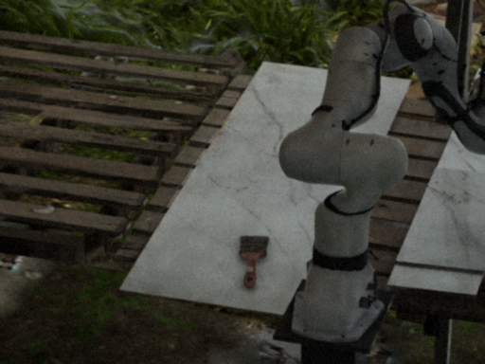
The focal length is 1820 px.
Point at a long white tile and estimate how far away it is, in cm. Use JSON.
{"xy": [417, 282], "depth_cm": 405.7}
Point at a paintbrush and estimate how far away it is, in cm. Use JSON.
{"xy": [258, 245], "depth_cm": 425.4}
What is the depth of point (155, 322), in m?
5.52
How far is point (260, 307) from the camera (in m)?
4.05
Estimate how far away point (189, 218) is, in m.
4.39
